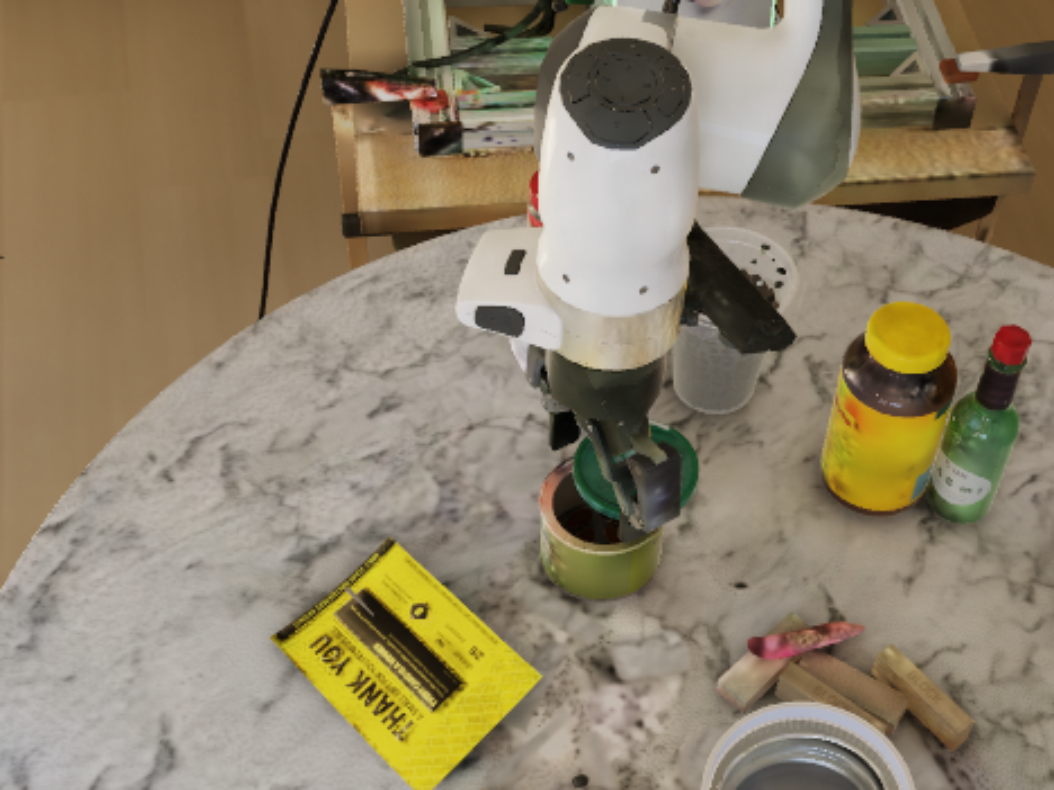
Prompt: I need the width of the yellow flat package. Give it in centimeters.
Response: 10.4 cm.

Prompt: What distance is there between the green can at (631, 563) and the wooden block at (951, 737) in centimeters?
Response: 23.9 cm.

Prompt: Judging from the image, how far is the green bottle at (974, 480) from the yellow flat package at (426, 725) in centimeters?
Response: 41.1 cm.

